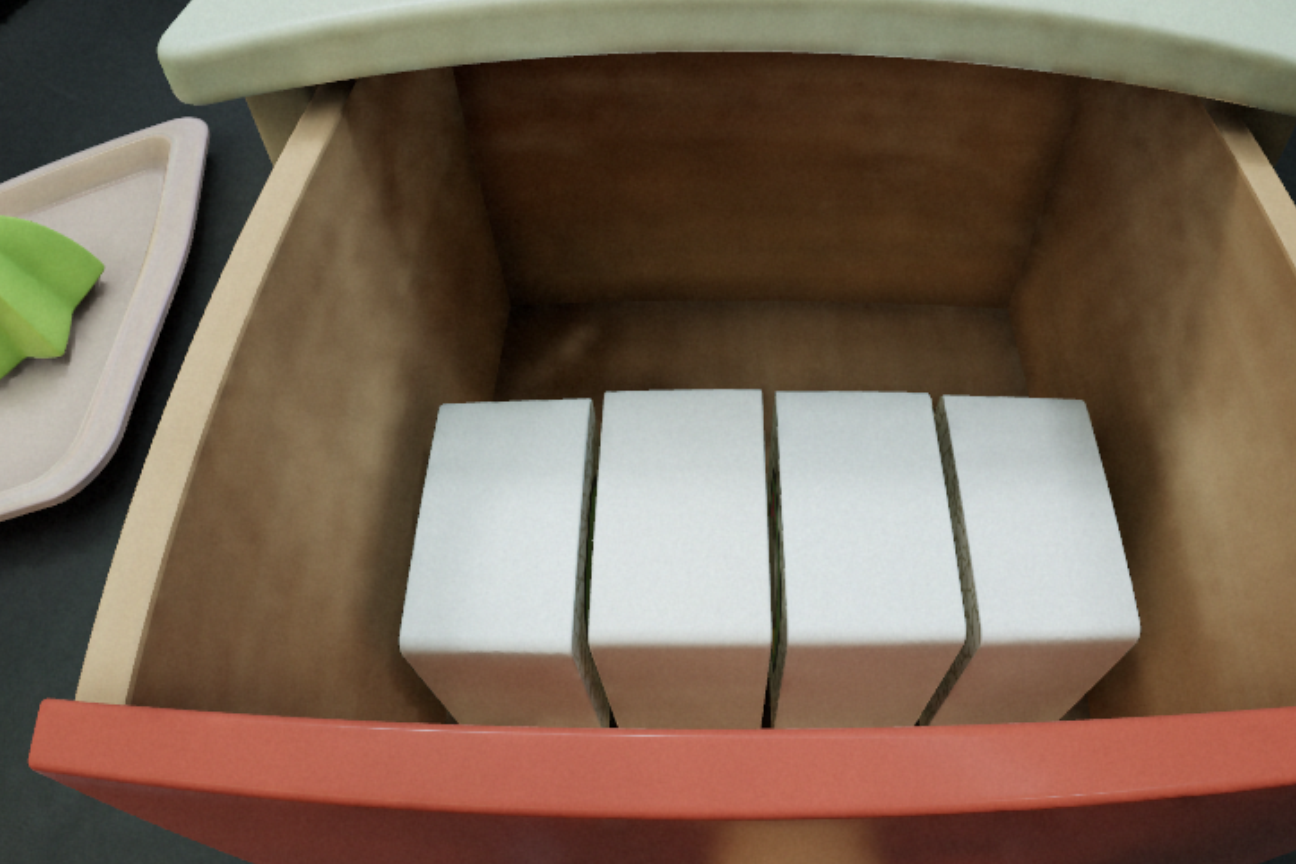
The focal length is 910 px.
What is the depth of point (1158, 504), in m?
0.114
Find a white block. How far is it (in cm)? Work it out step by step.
Position in the image: (687, 639)
Edges: (591, 559), (768, 559)
Span in the image = 768 - 591 = 177 px
True span ≈ 2.1 cm
Depth = focal length · true span / span in the image = 910 · 2.1 / 177 = 10.8 cm
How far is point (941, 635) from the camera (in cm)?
10.3
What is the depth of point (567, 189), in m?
0.152
